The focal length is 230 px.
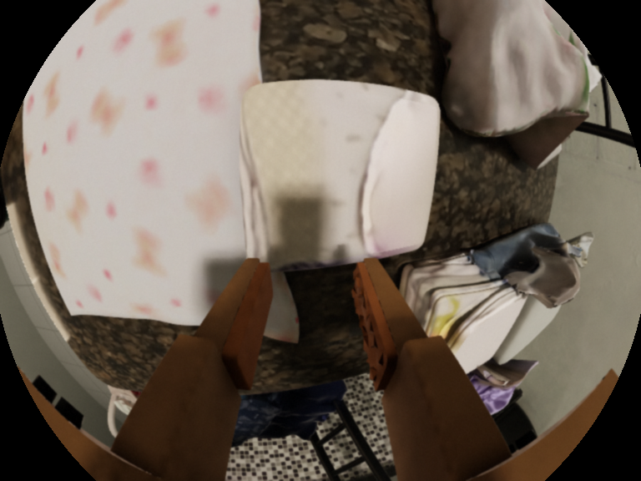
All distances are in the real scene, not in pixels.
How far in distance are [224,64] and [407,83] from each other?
0.13m

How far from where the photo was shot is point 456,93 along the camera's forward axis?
118mm

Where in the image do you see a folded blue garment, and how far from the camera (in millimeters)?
(506, 263), 178 millimeters

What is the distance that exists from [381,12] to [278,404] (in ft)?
1.82

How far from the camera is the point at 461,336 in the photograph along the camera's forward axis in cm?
12.3

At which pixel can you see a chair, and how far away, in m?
(364, 445), 0.318 m

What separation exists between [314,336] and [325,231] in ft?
0.44

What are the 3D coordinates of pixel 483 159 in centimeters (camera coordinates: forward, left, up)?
(17.1, -15.9, 7.9)

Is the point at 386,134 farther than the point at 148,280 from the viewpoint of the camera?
No

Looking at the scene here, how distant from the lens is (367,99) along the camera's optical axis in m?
0.09

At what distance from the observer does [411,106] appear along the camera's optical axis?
96mm

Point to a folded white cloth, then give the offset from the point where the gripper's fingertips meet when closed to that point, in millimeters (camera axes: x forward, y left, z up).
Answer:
(310, 199), offset (36, 2, 31)

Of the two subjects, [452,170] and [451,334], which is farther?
[452,170]

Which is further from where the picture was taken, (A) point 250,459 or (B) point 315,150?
(A) point 250,459

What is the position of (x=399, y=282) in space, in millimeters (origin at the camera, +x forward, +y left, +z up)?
(201, -74, -40)

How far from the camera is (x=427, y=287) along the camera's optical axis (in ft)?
0.49

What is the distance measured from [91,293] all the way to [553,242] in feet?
1.53

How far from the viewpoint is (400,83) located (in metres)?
0.13

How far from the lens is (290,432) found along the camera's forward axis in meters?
0.40

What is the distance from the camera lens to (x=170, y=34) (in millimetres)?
79
